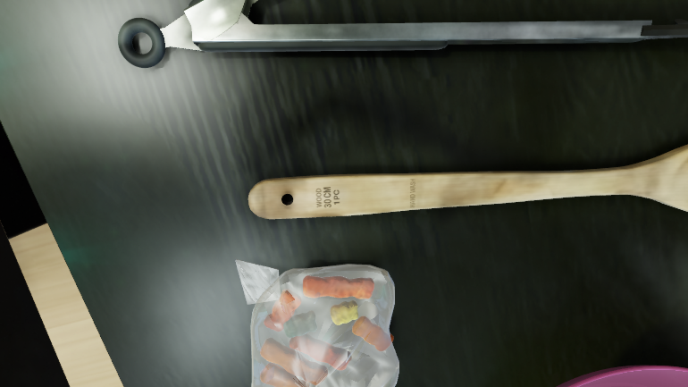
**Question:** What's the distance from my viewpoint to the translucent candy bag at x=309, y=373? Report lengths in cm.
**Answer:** 19.4 cm

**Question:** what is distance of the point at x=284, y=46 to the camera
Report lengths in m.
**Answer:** 0.172 m

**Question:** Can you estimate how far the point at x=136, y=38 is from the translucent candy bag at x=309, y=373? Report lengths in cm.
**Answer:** 19.8 cm

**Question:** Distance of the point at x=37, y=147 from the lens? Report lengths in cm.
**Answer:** 18.0 cm

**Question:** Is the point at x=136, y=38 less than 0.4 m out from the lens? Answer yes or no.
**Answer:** yes

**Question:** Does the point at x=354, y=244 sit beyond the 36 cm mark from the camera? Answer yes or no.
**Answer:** no

